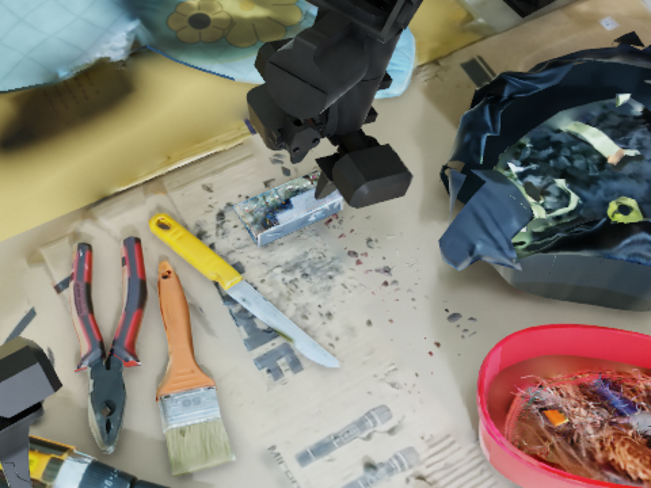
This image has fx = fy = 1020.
Q: I need to know which is nearer the camera, the spot at pixel (158,53) or the orange handled paintbrush at (183,399).
A: the orange handled paintbrush at (183,399)
Q: How far away from the viewer does the spot at pixel (640,75) sit?
A: ~106.7cm
Q: Estimate how far from the lens the spot at pixel (423,151) is.
A: ~106.9cm
Q: How far does the camera sit from the yellow handled knife at (236,288)?
A: ~96.1cm
